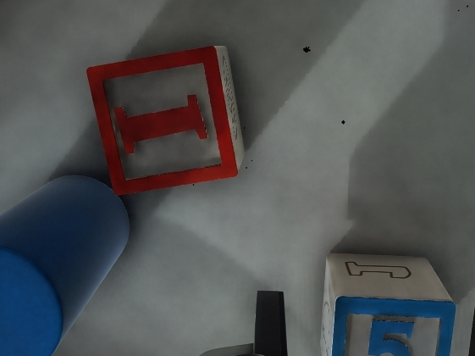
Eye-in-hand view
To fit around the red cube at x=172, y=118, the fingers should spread 35 mm.
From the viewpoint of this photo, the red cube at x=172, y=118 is 140 mm away.
